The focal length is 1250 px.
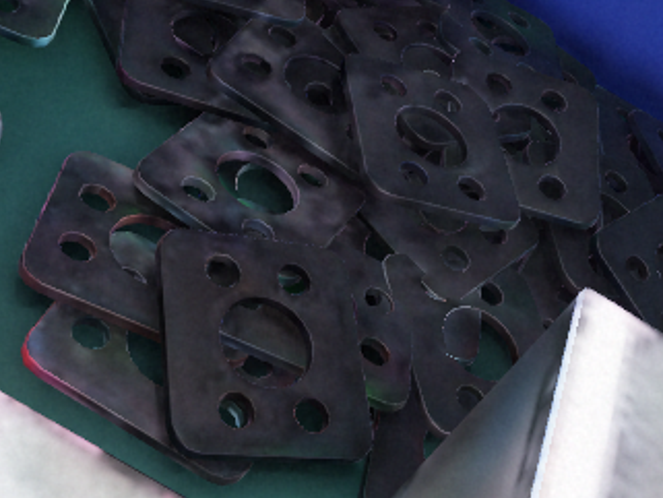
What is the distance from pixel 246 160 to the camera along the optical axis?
35.4 cm

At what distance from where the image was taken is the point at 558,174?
0.38m

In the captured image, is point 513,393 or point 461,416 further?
point 461,416

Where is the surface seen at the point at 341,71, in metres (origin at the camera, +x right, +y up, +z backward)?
(0.003, 0.053, -0.371)

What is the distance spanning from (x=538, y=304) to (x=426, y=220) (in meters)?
0.04

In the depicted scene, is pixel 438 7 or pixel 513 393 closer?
pixel 513 393

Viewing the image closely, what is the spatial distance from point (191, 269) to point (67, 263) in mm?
29

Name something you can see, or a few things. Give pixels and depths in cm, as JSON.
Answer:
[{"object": "dark grey plate", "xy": [269, 434], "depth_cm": 29.2}]

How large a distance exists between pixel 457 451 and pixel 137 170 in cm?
19.0

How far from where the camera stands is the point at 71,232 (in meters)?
0.31

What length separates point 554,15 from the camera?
0.46 metres

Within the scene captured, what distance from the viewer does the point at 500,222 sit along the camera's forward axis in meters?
0.35

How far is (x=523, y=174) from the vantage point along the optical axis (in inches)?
14.90

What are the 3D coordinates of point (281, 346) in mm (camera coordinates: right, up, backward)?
(-12, -24, -311)

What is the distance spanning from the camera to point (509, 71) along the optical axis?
1.320 feet

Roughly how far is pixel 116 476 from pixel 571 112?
0.25 meters

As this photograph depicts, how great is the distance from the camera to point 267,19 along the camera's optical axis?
0.38 meters
